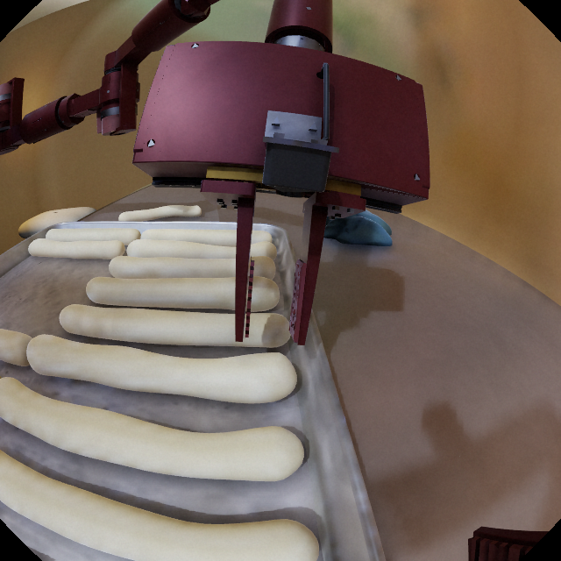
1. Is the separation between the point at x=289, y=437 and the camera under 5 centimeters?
Nope
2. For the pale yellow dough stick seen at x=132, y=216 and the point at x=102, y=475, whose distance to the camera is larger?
The pale yellow dough stick seen at x=132, y=216
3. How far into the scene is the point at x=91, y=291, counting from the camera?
20.8 centimeters
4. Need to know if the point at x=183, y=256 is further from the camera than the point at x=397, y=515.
Yep
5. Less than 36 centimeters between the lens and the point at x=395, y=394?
Yep
